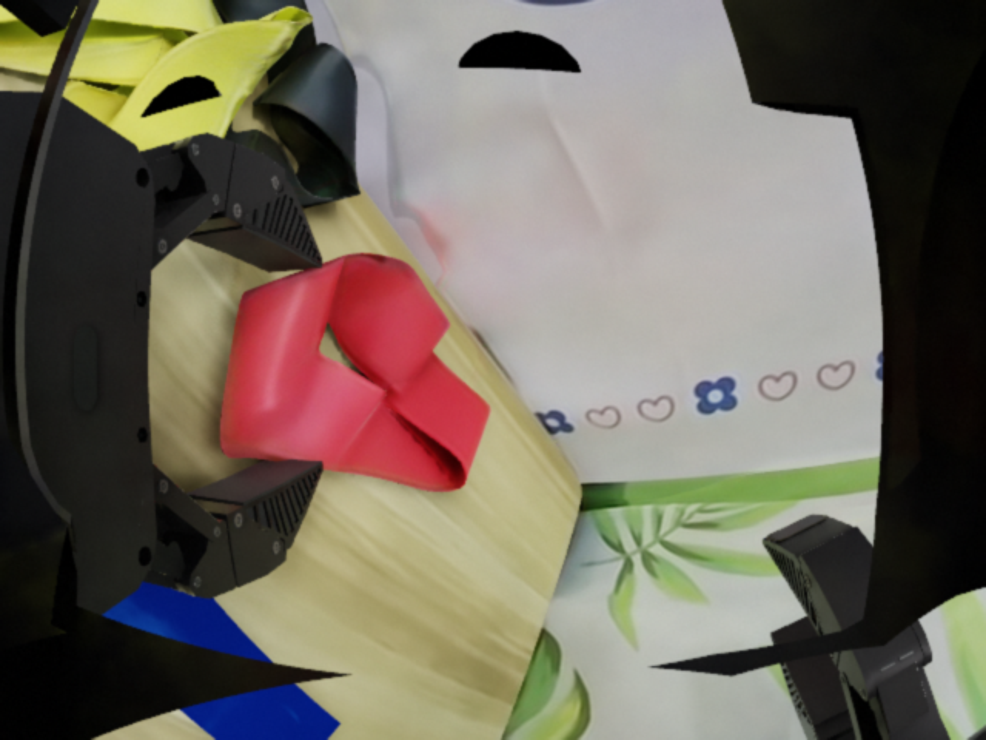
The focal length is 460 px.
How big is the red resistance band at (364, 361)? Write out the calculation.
Physical span ≈ 11.0 cm
Edges: (345, 473), (382, 256)
Span in pixels = √((382 − 345)² + (473 − 256)²) = 220 px
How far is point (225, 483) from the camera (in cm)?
14.2
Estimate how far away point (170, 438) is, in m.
0.159
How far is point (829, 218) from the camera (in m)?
0.172
